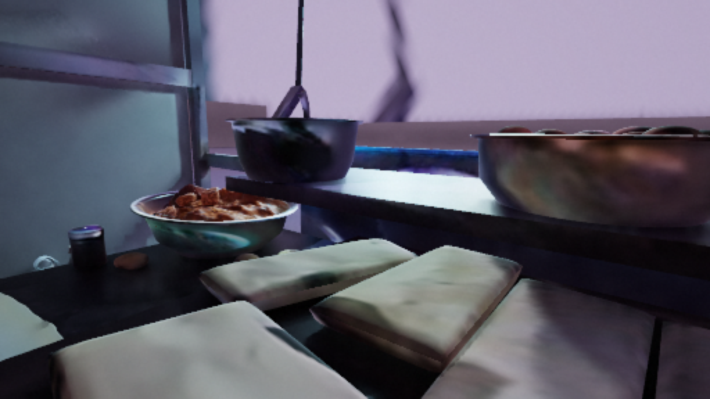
How far apart, point to point, are the packet at pixel (445, 305) and the point at (168, 137)?
1190 mm
How far apart, point to point, are the metal food bowl at pixel (215, 241) and the large dark pot at pixel (323, 147)?
335 mm
How far apart, point to point, are the point at (454, 331) and the point at (422, 374)?
28 mm
